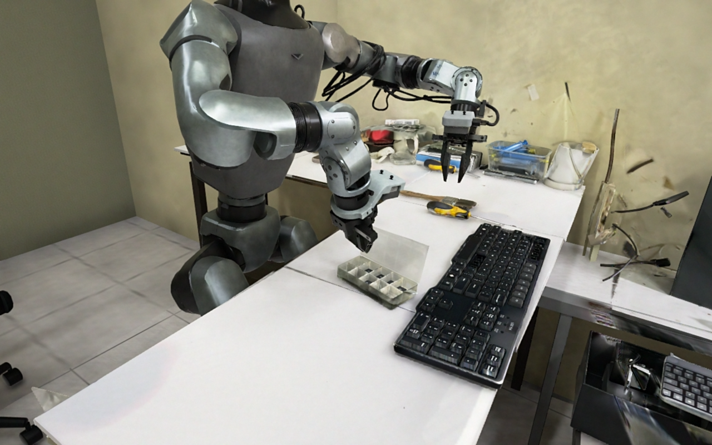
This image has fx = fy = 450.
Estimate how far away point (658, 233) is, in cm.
115.0
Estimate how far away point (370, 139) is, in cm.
144.8
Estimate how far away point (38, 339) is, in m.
1.646
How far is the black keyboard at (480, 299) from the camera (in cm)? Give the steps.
Physical size ~ 13.4 cm
Opposite edges: (436, 284), (525, 314)
Apparent size = sqrt((525 - 436)**2 + (314 - 284)**2) = 94 px
Distance from the camera = focal length * physical size / apparent size = 450 * 13.4 / 94 = 64.1 cm
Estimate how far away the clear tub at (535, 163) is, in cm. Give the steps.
Physical size ~ 15.5 cm
Opposite edges: (487, 153), (547, 164)
Apparent size = sqrt((547 - 487)**2 + (164 - 153)**2) = 61 px
Distance from the camera = focal length * physical size / apparent size = 450 * 15.5 / 61 = 114.3 cm
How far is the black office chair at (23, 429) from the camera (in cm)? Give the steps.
Physical size ~ 11.0 cm
Opposite edges: (4, 416), (38, 440)
Apparent size = sqrt((38 - 4)**2 + (440 - 416)**2) = 42 px
Distance from the camera = focal length * physical size / apparent size = 450 * 11.0 / 42 = 117.9 cm
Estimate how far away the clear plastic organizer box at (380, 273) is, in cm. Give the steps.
Physical size ~ 10.7 cm
Opposite edges: (367, 295), (404, 237)
Apparent size = sqrt((404 - 367)**2 + (295 - 237)**2) = 69 px
Distance from the camera = focal length * physical size / apparent size = 450 * 10.7 / 69 = 69.8 cm
